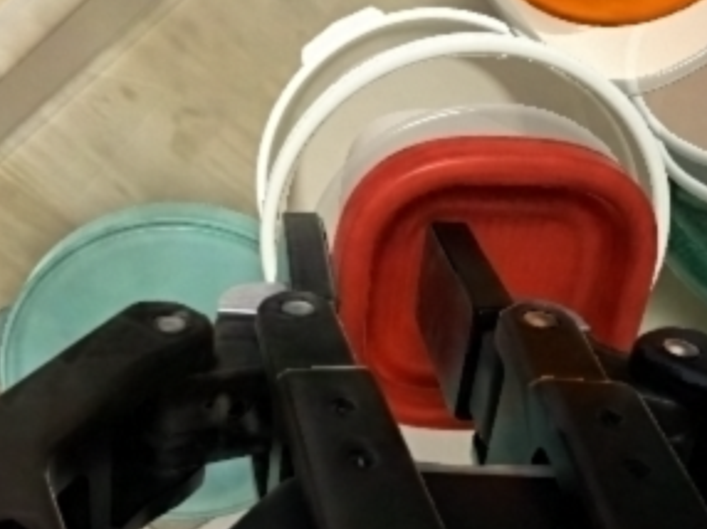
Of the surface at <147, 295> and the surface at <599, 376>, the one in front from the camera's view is the surface at <599, 376>.
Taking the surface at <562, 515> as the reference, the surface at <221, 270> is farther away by 0.165 m.
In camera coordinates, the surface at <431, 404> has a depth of 0.197 m.
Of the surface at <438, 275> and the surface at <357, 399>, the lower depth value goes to the surface at <357, 399>.
